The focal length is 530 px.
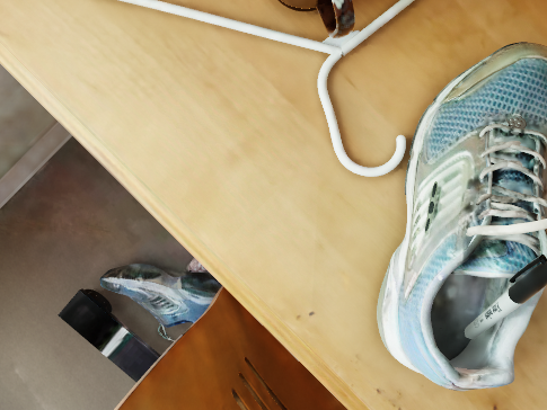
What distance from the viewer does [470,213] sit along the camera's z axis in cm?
34.3

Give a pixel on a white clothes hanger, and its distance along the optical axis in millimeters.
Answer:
(325, 46), 423 millimeters

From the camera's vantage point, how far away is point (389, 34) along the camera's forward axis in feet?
1.409

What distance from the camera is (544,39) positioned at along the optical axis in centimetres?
42.8

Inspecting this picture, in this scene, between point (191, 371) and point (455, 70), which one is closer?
point (455, 70)

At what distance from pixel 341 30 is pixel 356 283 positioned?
0.201 metres

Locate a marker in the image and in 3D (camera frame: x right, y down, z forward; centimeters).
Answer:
(475, 328), at (14.7, 9.0, 38.4)

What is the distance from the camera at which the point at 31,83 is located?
1.438 ft

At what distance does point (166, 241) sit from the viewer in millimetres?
1168

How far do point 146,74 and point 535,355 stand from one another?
398 mm

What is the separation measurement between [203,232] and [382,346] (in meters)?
0.176

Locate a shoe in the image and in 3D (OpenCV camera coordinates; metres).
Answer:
(186, 299), at (-0.177, 0.192, 1.082)

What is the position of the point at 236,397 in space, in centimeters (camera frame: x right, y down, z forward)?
(-4.1, 21.4, 59.2)

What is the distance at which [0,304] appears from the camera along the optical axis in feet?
3.859

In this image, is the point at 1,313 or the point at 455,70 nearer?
the point at 455,70

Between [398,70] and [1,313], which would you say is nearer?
[398,70]

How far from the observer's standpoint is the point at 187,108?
17.06 inches

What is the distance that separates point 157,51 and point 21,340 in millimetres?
975

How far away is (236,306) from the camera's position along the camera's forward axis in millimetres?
744

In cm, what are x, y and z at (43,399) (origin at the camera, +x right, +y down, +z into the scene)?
(-50.9, 42.9, 118.2)
